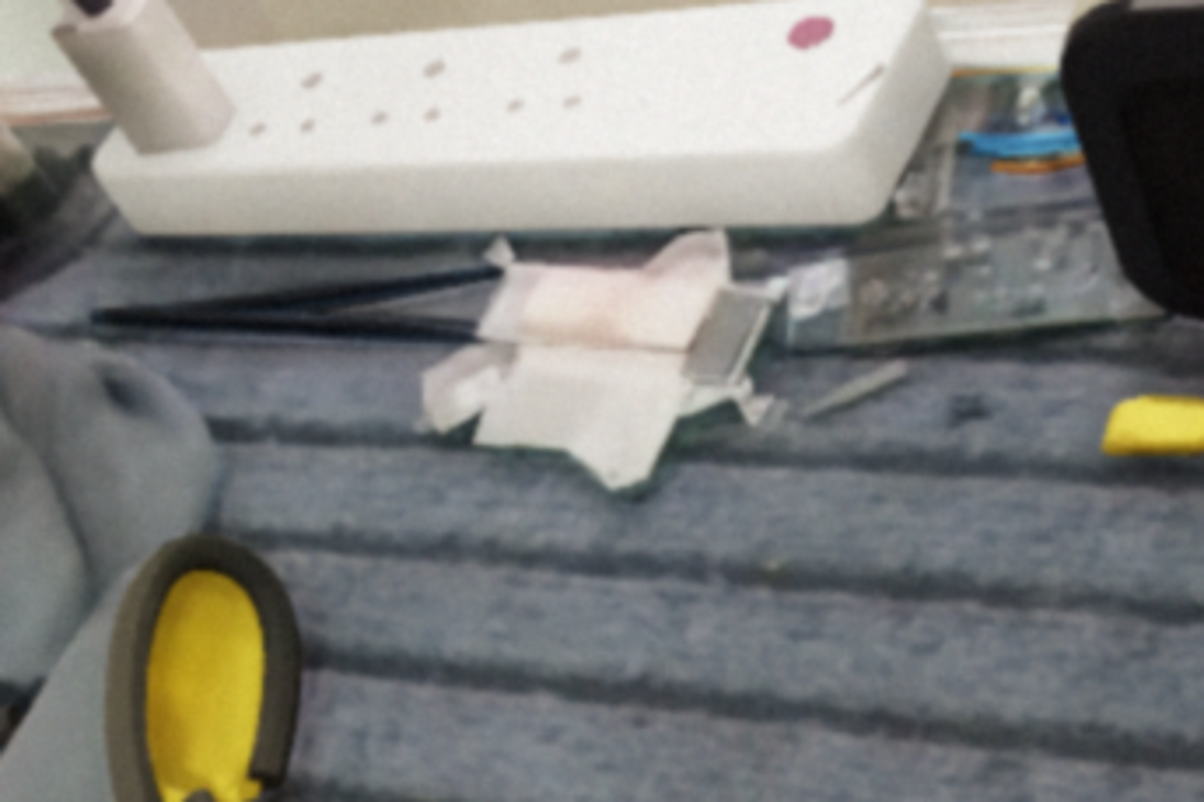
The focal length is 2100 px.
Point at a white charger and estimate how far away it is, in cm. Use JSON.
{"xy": [120, 50], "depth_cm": 60.1}
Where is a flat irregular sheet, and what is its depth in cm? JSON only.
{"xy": [572, 355], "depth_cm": 53.5}
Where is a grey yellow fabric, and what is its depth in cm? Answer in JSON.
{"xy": [33, 534], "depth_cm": 52.7}
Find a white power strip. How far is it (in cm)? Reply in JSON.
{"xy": [652, 155], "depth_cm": 54.9}
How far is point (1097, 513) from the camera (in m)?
0.458
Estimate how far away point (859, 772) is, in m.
0.434
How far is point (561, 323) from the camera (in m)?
0.542
